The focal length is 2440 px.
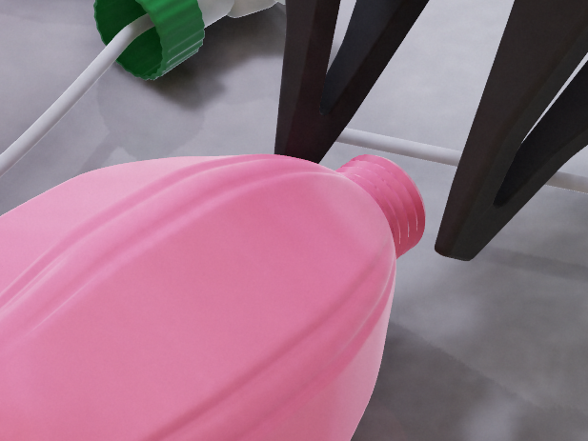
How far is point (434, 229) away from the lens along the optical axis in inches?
24.24

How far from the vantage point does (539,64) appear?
51.5 cm

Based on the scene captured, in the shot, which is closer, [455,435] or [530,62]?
[530,62]

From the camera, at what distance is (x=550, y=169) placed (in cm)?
55.2

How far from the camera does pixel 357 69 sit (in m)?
0.574

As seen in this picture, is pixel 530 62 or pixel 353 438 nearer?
pixel 530 62

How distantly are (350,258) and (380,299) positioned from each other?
1.3 cm

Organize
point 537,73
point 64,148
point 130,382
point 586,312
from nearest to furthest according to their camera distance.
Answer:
point 130,382
point 537,73
point 586,312
point 64,148

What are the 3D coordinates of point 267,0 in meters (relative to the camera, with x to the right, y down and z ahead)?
(-0.007, -0.061, 0.670)

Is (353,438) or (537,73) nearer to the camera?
(537,73)

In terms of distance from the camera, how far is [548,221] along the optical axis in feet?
2.031

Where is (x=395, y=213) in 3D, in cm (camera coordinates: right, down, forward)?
(2.3, -0.2, 55.1)

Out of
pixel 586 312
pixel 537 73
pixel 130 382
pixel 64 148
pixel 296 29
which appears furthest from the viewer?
pixel 64 148

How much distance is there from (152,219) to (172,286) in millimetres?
16

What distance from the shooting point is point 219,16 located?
2.183 ft

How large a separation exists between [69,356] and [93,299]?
0.042ft

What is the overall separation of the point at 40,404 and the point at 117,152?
19.0 centimetres

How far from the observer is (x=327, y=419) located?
50.0cm

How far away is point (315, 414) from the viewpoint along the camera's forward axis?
1.619 feet

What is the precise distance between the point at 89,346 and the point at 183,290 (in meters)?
0.024

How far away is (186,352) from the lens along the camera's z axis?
1.542ft

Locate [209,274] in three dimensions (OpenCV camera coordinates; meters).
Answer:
(-0.017, 0.011, 0.481)

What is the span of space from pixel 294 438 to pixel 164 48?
0.182 metres
